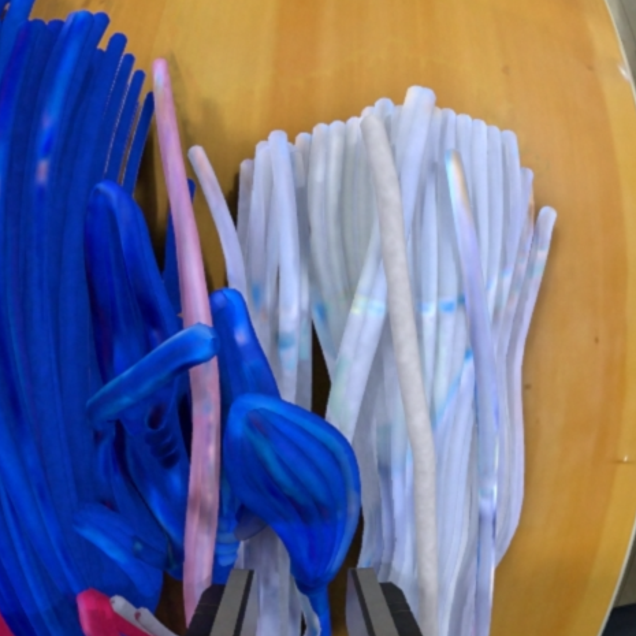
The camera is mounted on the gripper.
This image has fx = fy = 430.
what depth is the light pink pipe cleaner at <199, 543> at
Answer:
0.107 m
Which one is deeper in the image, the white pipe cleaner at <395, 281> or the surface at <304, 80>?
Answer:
the surface at <304, 80>
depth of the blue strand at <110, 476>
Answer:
0.114 m
